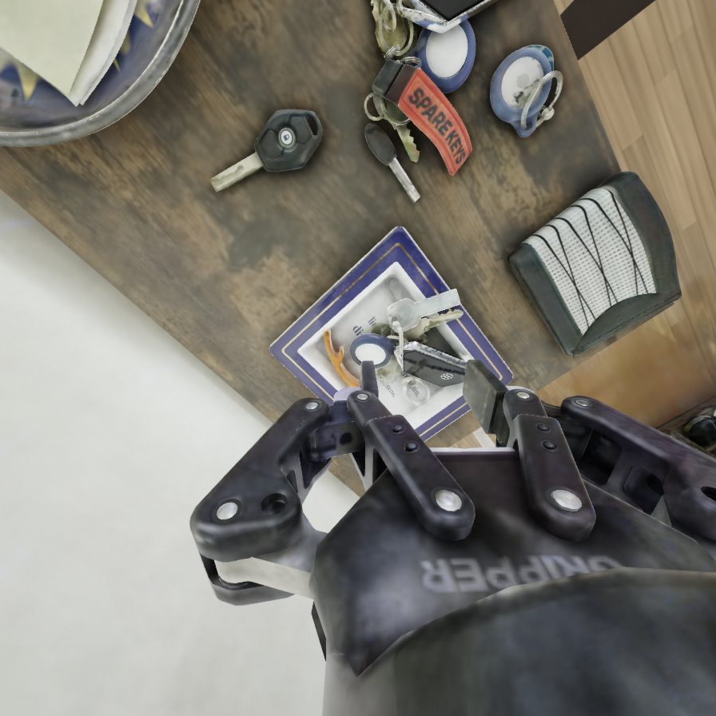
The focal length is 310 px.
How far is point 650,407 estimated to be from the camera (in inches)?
46.11

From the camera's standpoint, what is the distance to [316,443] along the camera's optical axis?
109mm

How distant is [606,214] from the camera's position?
0.219 metres

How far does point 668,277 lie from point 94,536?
40.9 cm

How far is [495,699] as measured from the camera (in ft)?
0.081

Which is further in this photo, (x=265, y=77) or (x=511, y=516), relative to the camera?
(x=265, y=77)

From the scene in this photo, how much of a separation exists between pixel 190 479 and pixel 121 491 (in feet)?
0.141

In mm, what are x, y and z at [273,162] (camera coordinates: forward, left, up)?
(224, 58, 133)

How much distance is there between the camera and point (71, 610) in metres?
0.130

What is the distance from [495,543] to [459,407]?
22.8 centimetres

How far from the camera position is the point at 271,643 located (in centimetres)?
18.1

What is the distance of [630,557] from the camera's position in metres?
0.056

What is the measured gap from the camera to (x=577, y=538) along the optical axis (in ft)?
0.195

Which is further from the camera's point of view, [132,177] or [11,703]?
[132,177]

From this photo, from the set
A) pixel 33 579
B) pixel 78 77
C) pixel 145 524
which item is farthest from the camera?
pixel 78 77

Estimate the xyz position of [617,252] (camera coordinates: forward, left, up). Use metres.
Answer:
(0.225, -0.189, 0.075)

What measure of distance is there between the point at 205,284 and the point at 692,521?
0.986 feet
